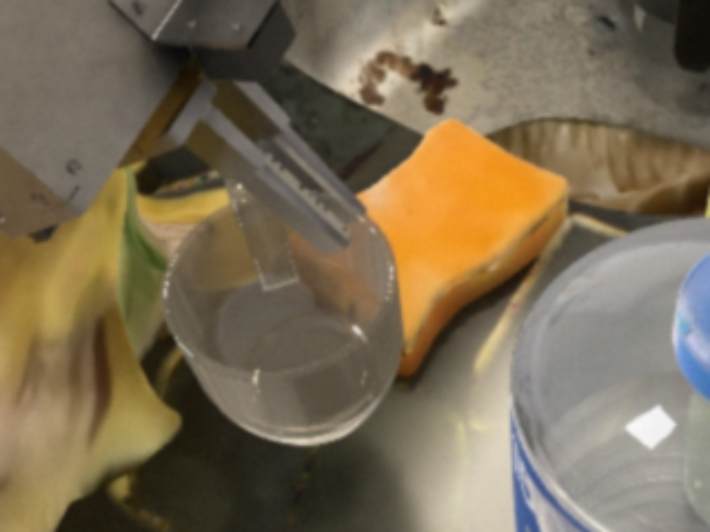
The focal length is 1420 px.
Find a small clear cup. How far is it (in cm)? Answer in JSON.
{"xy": [225, 289], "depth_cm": 52.0}
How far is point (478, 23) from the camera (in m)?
0.924
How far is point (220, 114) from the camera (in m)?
0.463
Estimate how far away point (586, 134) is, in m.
0.859
